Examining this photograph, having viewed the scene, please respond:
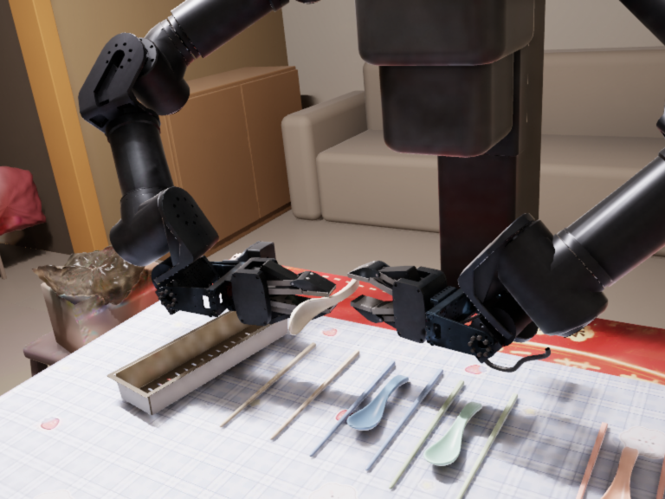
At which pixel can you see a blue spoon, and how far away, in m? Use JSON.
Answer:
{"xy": [365, 423], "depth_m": 0.871}

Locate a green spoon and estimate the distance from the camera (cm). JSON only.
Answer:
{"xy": [439, 450], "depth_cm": 80.4}

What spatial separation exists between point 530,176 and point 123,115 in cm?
73.2

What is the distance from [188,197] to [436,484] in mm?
500

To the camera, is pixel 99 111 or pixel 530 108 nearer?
pixel 99 111

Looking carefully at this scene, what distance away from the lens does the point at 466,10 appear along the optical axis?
2.894 ft

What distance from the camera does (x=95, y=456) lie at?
2.836 feet

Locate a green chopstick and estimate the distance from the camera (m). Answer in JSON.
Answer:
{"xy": [474, 469], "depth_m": 0.767}

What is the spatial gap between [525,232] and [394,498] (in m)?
0.331

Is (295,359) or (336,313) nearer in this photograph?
(295,359)

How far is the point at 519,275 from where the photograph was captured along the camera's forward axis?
2.256 feet

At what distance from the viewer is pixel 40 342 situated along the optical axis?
70.62 inches

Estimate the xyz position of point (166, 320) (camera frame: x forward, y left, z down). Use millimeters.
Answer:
(1204, 298, 127)

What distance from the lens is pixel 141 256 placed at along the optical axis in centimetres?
93.7

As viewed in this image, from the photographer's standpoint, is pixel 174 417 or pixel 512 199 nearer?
pixel 174 417

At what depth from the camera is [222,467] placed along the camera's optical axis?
32.39 inches

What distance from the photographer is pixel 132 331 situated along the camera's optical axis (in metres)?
1.175

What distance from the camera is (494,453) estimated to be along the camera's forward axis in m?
0.798

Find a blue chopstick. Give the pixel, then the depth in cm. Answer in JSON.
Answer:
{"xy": [336, 426], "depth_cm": 86.7}

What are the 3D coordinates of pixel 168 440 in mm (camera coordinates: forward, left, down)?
(882, 216, 252)

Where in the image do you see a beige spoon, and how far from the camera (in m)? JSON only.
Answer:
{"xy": [317, 305], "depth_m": 0.874}

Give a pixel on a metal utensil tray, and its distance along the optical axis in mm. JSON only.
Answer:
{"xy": [168, 356], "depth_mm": 1035}

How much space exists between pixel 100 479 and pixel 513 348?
60.8cm
